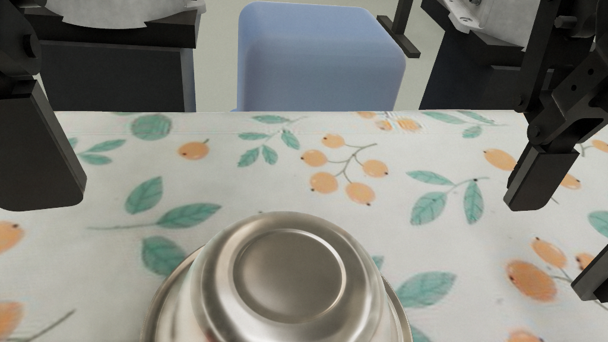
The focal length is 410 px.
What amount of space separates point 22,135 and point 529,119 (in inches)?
8.15

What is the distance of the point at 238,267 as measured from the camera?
0.170 meters

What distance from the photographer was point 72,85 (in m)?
0.429

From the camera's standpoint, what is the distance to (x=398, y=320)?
0.207 metres

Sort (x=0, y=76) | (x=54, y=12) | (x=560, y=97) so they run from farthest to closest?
1. (x=54, y=12)
2. (x=560, y=97)
3. (x=0, y=76)

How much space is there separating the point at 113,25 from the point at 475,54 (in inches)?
15.99

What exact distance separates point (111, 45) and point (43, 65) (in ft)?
0.233

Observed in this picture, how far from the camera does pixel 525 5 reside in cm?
46.9

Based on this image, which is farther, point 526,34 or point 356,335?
point 526,34

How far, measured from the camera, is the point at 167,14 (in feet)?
1.391

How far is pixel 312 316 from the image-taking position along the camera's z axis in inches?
6.16

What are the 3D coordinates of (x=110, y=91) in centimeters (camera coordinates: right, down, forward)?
(-20.8, -8.5, 43.9)

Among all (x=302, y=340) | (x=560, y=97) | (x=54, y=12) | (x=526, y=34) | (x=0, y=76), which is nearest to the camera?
(x=0, y=76)

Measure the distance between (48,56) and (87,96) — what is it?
0.169 feet

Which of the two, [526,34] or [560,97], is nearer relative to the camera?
[560,97]

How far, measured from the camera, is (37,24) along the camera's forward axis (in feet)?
1.295

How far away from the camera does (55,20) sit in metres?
0.395

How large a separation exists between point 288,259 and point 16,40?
4.91 inches

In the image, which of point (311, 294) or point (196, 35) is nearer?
point (311, 294)

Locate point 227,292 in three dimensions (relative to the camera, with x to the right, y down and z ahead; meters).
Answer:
(-0.030, 0.047, 0.160)

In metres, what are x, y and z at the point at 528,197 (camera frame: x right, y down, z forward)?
(0.115, 0.014, 0.209)

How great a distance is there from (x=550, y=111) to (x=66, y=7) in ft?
1.363

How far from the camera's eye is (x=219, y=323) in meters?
0.151
